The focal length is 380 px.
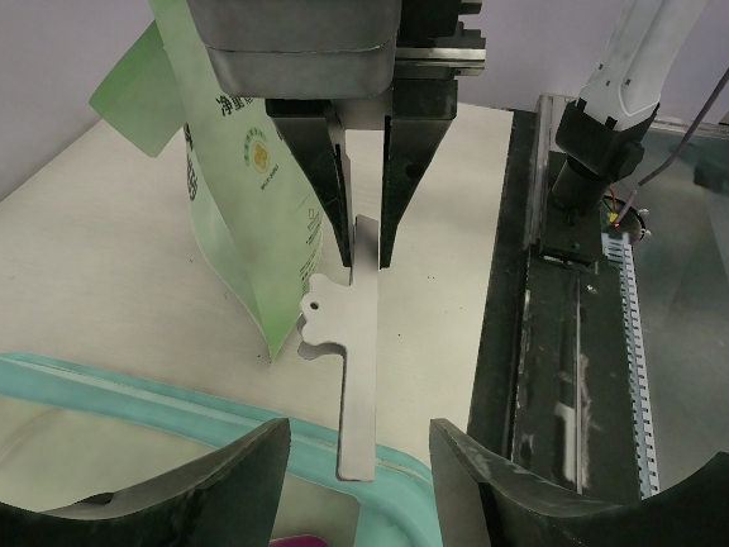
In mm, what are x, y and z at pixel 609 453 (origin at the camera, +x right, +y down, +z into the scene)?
(232, 171, 355)

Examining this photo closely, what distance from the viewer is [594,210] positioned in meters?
0.495

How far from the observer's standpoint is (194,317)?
0.460 m

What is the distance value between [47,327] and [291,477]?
0.340 m

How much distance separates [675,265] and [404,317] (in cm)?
35.9

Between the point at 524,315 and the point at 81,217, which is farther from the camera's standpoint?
the point at 81,217

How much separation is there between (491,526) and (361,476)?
0.107m

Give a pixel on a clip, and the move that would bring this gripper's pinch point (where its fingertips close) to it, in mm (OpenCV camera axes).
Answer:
[323, 313], offset (-18, -26, 69)

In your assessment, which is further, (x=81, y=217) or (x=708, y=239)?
(x=81, y=217)

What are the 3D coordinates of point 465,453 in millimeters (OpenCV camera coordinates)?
(24, 42, 89)

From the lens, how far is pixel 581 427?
0.370 meters

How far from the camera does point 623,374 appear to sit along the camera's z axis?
39.9 centimetres

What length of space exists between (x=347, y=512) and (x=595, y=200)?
45.9cm

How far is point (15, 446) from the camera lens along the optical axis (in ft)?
1.244

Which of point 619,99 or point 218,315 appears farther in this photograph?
point 218,315

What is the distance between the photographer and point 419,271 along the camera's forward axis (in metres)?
0.491

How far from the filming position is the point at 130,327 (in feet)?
1.491

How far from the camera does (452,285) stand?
47.7cm
